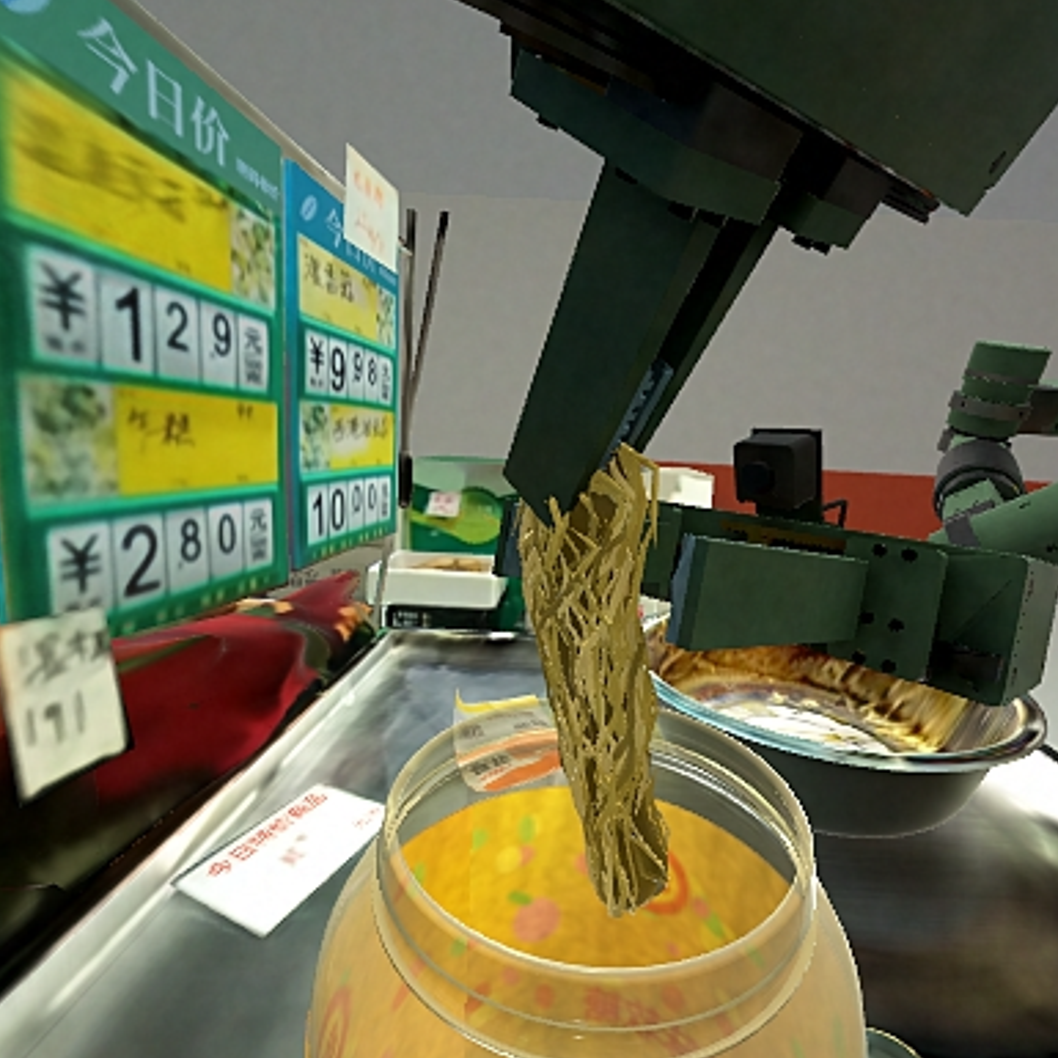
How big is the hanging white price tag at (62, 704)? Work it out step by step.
Real size ≈ 8.6 cm
Edges: (45, 616), (77, 777)
Apparent size = √((77 - 45)² + (777 - 616)²) = 164 px
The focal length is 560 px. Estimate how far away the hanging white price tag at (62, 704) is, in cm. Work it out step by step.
Distance = focal length × real size / apparent size = 560 × 8.6 / 164 = 29.4 cm
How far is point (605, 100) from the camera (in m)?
0.07
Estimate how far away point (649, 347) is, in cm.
10.5
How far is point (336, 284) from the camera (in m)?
0.54
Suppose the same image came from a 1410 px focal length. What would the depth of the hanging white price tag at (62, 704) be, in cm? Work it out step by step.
Distance = focal length × real size / apparent size = 1410 × 8.6 / 164 = 73.9 cm
